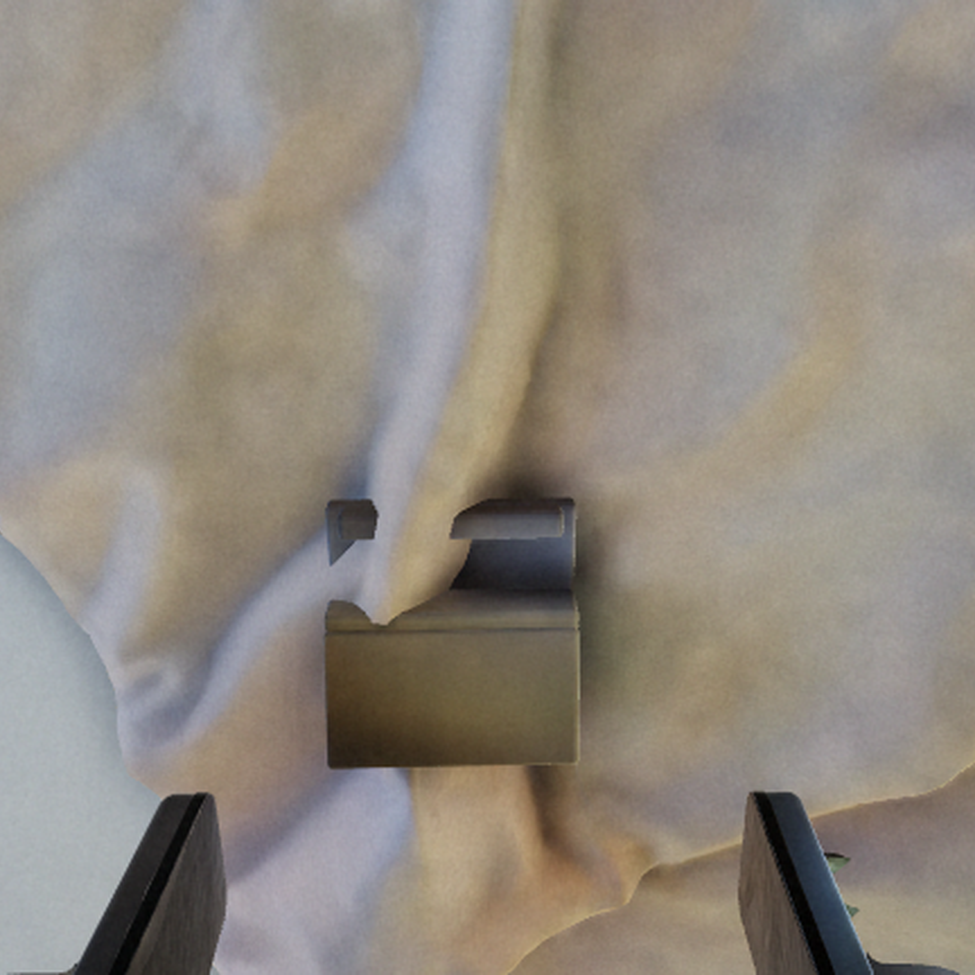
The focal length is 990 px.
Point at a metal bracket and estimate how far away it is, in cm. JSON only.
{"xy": [504, 707], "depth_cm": 16.8}
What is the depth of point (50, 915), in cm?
21.9
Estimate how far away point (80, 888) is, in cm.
21.6
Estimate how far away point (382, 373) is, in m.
0.170
